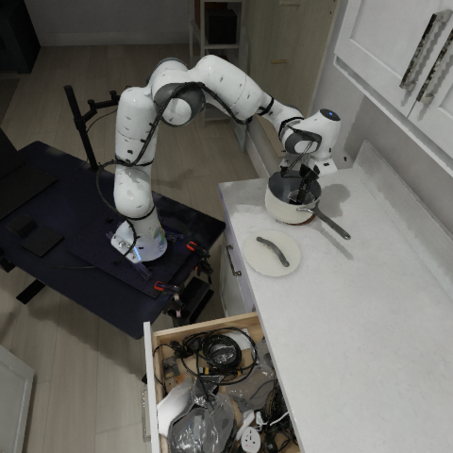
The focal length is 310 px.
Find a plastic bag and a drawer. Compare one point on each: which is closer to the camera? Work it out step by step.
Plastic bag: at (181, 402), depth ≈ 85.6 cm
Drawer: at (253, 322), depth ≈ 108.7 cm
Comparison: 85.6 < 108.7
Closer: plastic bag
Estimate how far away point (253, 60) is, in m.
2.536
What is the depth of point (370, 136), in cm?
132.0
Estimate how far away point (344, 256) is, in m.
1.109
